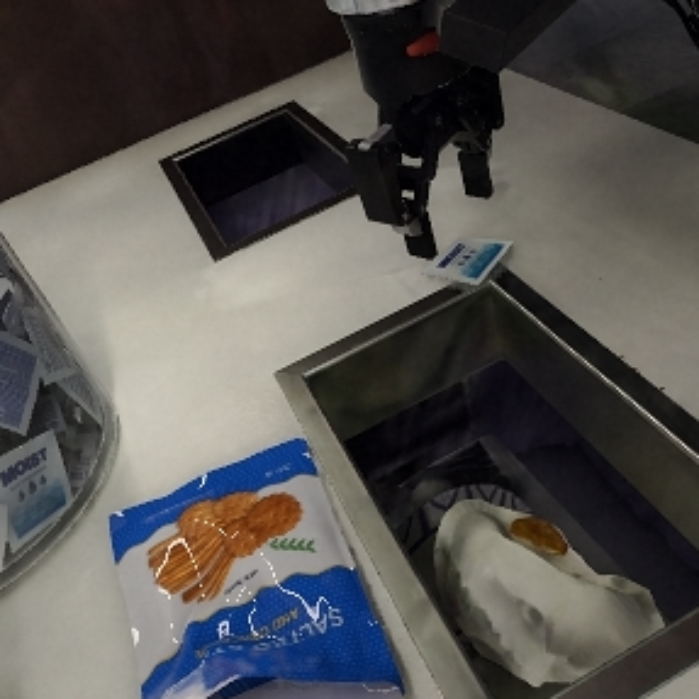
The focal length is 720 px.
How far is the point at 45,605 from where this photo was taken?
0.422 meters

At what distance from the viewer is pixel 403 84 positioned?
415mm

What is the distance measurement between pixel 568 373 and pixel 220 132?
58.9 cm

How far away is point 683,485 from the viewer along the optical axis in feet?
1.313

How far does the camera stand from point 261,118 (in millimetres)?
875

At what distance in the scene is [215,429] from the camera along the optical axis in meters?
0.490

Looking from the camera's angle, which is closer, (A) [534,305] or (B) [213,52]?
(A) [534,305]

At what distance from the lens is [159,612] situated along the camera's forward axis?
0.376 metres

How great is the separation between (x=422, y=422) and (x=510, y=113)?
0.320m

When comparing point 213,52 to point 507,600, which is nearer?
point 507,600

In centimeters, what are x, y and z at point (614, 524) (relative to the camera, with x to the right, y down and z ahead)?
(24.4, 15.9, 68.5)

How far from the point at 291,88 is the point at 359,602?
744mm

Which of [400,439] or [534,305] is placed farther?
[400,439]

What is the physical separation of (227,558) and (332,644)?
78 millimetres

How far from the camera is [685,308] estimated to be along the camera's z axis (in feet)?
1.488

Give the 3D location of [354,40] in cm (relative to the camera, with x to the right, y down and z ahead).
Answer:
(0.2, -18.6, 41.5)

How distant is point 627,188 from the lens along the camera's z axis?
22.09 inches

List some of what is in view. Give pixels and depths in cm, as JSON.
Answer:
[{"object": "blue snack bag", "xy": [283, 580], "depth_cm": 36.4}]
